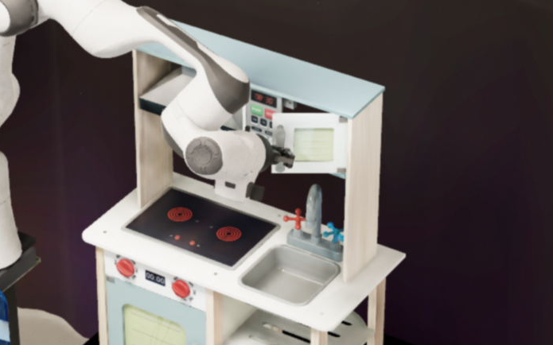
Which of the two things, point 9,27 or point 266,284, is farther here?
point 266,284

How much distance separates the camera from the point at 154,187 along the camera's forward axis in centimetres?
456.3

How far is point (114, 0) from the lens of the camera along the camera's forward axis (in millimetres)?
3910

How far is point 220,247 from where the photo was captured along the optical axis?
14.500 ft

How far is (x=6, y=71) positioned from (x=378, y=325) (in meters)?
0.958

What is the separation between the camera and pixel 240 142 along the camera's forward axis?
3.878 metres

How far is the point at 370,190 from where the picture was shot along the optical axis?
428.7 centimetres

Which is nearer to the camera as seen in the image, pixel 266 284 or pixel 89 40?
pixel 89 40

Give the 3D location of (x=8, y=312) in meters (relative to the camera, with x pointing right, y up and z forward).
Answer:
(-0.564, -0.294, 4.548)

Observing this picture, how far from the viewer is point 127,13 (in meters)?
3.889

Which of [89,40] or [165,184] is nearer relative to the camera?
[89,40]

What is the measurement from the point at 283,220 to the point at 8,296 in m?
0.611

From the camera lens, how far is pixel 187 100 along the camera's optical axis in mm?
3868

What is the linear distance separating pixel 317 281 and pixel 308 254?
5.8 centimetres

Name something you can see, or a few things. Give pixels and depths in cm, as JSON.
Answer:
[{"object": "sink basin", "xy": [309, 277], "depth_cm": 442.2}]

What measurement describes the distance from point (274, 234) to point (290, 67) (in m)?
0.398

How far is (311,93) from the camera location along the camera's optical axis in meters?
4.169

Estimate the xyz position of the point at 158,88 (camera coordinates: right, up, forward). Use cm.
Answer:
(-23.7, 16.9, 436.3)
